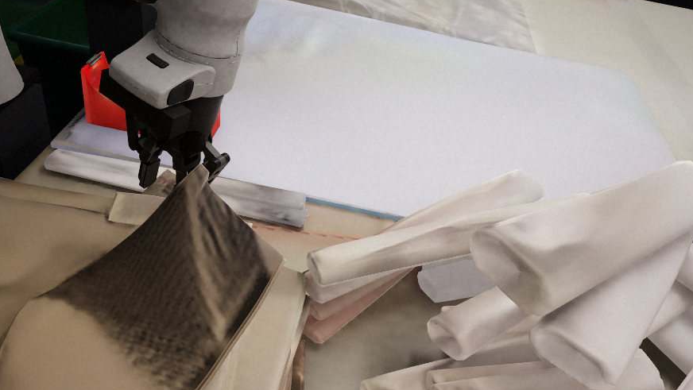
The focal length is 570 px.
Judge whether the rolled white strip near (520, 254) lies more than 300 millimetres away from the camera.
Yep
Which object has the greater depth, the point at (79, 328) or the point at (158, 82)? Tell me briefly.
The point at (158, 82), by depth.
Of the point at (13, 105) and the point at (520, 269), is the latter farther from the camera?
Nope
Looking at this photo, what's the depth of the point at (34, 60)? Tell me briefly.
Close to 1728 millimetres.
What's the camera's distance to the point at (206, 83)? Tell me briefly.
Roughly 554 millimetres.
Camera-to-point at (440, 16) range? Tell me briefly.
1486 millimetres from the camera.
